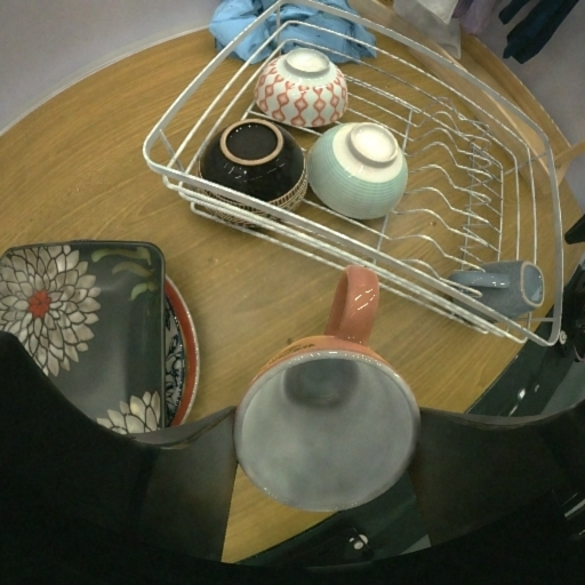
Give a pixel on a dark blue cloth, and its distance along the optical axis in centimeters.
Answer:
(523, 53), 26.0 centimeters

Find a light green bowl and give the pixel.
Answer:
(369, 153)

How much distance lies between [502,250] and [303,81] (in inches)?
13.70

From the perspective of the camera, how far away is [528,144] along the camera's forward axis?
0.34 metres

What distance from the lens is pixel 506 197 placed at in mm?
372

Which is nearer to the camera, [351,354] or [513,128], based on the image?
[351,354]

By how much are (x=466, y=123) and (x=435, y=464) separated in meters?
0.53

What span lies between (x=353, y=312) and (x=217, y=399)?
0.21 meters

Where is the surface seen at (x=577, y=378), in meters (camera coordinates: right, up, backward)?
(0.529, -0.160, -0.346)

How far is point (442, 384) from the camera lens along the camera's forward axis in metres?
0.30

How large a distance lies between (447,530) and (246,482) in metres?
0.24

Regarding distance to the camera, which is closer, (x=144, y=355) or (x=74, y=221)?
(x=144, y=355)

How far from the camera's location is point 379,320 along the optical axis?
303 millimetres

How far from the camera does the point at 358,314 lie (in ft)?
0.36

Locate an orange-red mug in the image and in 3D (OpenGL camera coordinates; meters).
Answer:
[353, 410], at (0.035, -0.067, -0.156)

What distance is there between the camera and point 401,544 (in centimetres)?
25.9

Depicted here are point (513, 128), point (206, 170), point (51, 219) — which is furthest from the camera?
point (513, 128)

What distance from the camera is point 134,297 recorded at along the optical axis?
222 mm

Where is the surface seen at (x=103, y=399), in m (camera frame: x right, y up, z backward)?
(-0.161, -0.091, -0.203)

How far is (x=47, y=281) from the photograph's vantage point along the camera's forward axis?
20.8 centimetres

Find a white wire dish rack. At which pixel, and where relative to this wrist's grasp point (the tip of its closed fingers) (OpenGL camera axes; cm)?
(559, 256), offset (27.8, 8.5, -10.8)
